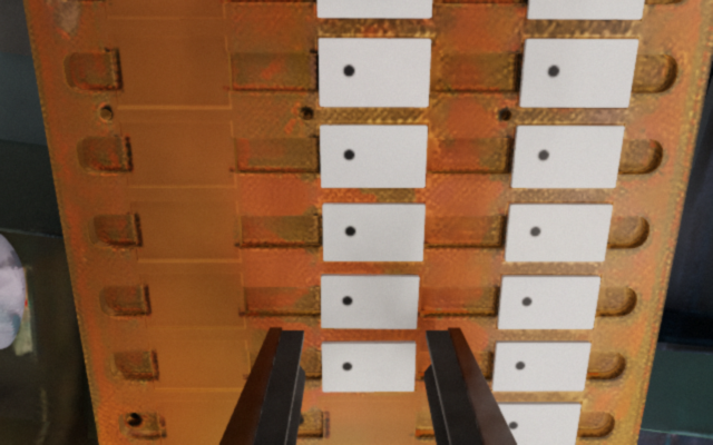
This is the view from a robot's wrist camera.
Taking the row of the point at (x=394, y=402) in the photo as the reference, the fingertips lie above it.
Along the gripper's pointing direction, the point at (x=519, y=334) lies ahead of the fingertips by 13 mm.
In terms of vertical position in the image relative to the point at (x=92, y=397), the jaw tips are further up.
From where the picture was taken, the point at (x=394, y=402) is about 220 mm away.
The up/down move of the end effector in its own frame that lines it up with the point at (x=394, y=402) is 31 mm down.
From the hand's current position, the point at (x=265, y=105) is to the left.
